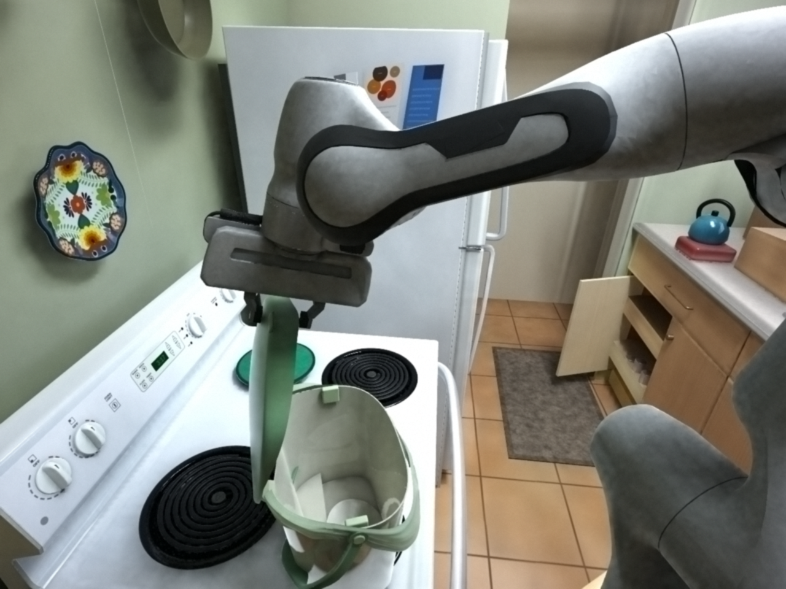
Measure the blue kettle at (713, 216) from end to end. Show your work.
Actual size ≈ 17.8 cm
Edge pixels: (705, 244), (719, 198)
Size in pixels = sqrt((719 - 705)^2 + (244 - 198)^2) = 48 px
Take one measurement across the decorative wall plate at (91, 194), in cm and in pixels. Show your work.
Actual size ≈ 20.7 cm
Edge pixels: (74, 142), (85, 260)
Size in pixels = sqrt((85 - 74)^2 + (260 - 142)^2) = 119 px
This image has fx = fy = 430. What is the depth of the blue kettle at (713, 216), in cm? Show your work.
Distance from the camera = focal length * actual size / size in pixels = 430 * 17.8 / 48 = 159.5 cm
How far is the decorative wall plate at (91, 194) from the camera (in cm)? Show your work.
Distance from the camera = focal length * actual size / size in pixels = 430 * 20.7 / 119 = 74.8 cm
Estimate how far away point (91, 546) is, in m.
0.711
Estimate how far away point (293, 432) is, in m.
0.734
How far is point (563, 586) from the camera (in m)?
1.530
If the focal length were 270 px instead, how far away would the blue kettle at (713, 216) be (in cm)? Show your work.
Distance from the camera = focal length * actual size / size in pixels = 270 * 17.8 / 48 = 100.1 cm
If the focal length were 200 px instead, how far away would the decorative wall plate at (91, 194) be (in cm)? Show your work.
Distance from the camera = focal length * actual size / size in pixels = 200 * 20.7 / 119 = 34.8 cm
